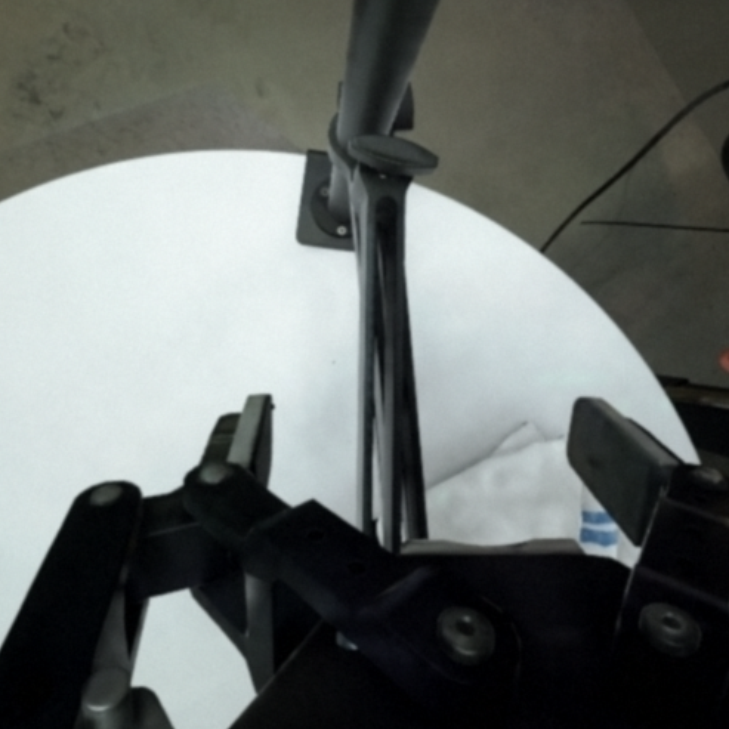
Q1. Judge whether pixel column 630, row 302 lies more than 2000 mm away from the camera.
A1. No.

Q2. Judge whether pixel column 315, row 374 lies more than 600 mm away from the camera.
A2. No.

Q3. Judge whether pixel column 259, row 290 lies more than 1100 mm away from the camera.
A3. No.

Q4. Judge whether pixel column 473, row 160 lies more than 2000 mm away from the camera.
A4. No.

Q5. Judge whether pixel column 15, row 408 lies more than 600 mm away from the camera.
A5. No.

